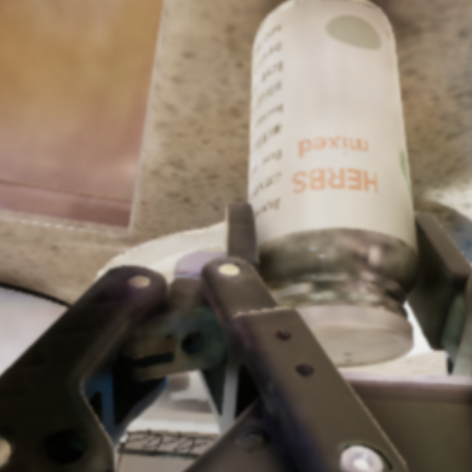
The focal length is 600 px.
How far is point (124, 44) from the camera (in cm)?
46.6
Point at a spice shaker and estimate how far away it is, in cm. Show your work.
Pixel: (316, 169)
Endpoints: (248, 188), (409, 171)
Apparent span = √((409 − 248)² + (188 − 171)²) = 162 px
Physical span ≈ 4.4 cm
Distance from the camera = focal length × physical span / apparent span = 600 × 4.4 / 162 = 16.3 cm
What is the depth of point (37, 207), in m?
0.366
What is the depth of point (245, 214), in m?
0.159
